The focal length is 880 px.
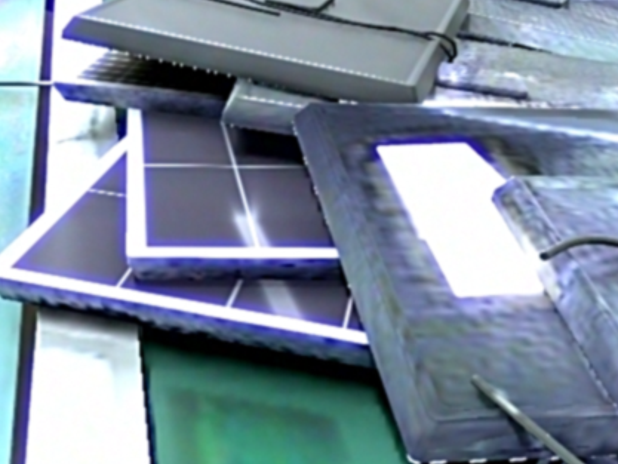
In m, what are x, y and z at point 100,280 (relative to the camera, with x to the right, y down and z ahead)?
(-0.069, 0.016, 0.286)

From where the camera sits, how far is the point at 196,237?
29.7 cm

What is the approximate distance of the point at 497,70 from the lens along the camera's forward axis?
0.456 m

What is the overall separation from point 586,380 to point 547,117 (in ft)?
0.478

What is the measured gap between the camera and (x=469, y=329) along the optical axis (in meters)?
0.251

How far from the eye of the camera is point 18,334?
30.1 cm

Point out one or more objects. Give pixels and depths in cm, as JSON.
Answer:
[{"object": "panel", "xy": [40, 263], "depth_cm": 29.2}]

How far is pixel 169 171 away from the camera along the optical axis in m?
0.346

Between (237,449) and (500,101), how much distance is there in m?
0.220

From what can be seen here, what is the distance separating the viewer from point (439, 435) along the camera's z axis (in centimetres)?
22.1

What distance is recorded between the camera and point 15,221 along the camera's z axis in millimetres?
366

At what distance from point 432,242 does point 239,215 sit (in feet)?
0.239

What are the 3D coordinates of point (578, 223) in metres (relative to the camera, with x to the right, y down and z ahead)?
(0.082, -0.003, 0.282)

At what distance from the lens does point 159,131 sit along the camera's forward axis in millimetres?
386
